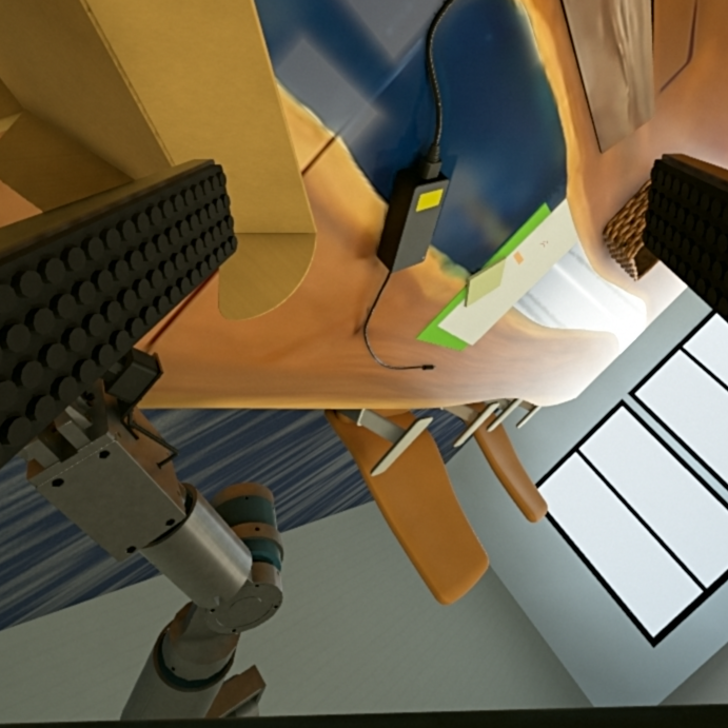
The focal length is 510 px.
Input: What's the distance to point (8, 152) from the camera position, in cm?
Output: 23.5 centimeters.
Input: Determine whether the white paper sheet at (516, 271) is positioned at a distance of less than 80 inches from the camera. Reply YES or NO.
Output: YES.
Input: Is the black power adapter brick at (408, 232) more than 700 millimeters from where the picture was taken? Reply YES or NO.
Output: NO.
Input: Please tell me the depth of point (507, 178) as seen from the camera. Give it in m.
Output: 0.607 meters.
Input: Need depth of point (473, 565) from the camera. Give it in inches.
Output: 71.0 inches.
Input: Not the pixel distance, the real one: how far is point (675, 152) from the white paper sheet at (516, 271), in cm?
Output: 45.5 centimeters.
